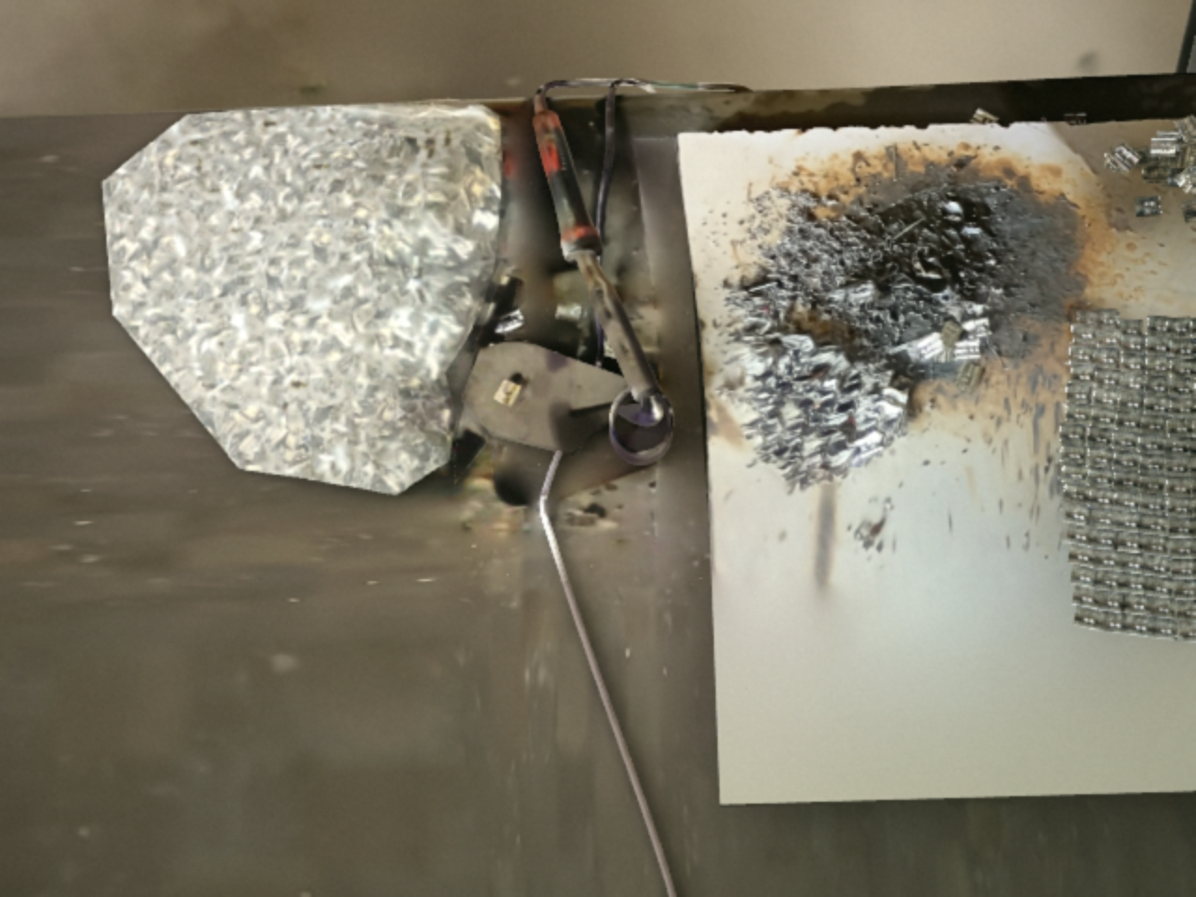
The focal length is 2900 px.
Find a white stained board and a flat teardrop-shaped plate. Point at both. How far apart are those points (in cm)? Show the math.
White stained board: at (912, 245), depth ≈ 208.9 cm
Flat teardrop-shaped plate: at (559, 395), depth ≈ 208.2 cm
Gap across the image ≈ 27.6 cm
Depth gap = 208.9 - 208.2 = 0.7 cm
Total distance = √(gap across the image² + depth gap²) = √(27.6² + 0.7²) = 27.6 cm
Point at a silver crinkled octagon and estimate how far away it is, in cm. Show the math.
Pixel: (234, 234)
Edges: (298, 108), (319, 481)
Span in pixels = √((319 - 298)² + (481 - 108)²) = 374 px
Real span ≈ 28.7 cm
Distance from the camera = focal length × real span / span in pixels = 2900 × 28.7 / 374 = 222.5 cm
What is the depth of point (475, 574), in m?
2.048
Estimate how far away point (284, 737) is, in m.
2.014
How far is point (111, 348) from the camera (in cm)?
210.9
